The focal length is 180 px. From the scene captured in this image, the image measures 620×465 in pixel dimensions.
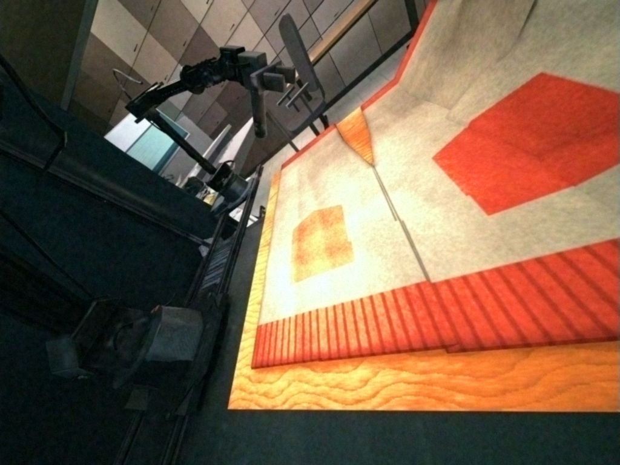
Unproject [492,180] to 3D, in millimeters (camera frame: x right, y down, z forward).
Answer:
(109, -31, 109)

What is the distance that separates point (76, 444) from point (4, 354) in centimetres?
20.4

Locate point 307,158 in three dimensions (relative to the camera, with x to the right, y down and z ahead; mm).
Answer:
(-3, -121, 299)

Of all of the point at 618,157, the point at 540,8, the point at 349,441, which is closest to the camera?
the point at 618,157

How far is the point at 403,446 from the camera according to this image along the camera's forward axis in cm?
14.1

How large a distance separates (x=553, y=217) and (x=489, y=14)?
0.14 meters

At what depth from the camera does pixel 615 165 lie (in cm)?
7.7

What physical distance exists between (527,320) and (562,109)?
11.1 cm

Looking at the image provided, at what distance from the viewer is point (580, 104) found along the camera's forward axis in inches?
3.55

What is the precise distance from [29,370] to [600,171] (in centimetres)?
72.5

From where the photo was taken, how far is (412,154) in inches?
6.27

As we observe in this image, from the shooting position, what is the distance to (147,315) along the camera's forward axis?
0.34m

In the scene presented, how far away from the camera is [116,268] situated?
45.1 cm

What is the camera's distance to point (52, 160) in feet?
0.54

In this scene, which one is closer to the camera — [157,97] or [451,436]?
[451,436]

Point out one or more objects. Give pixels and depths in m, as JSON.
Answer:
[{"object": "wooden platform", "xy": [563, 387], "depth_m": 0.064}]

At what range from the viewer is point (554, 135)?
0.317 feet

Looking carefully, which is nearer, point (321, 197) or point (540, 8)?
point (540, 8)
